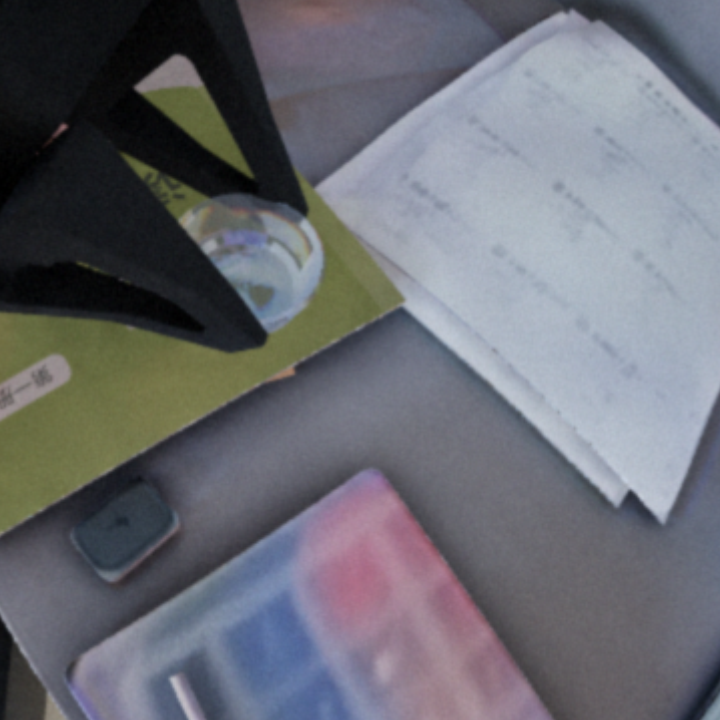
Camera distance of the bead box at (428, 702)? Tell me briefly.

Depth: 20.5 cm.

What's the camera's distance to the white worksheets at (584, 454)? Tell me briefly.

Roughly 28.4 cm from the viewpoint.

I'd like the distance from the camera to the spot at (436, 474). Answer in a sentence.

I'd say 26.7 cm.

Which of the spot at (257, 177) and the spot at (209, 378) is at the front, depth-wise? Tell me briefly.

The spot at (257, 177), it seems.

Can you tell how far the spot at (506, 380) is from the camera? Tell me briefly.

29.0 cm from the camera.

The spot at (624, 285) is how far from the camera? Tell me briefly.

Around 32.1 cm.

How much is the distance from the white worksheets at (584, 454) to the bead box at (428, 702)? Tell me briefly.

Close to 13.9 cm.

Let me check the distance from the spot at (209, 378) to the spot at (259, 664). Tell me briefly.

Around 11.3 cm, point to point.

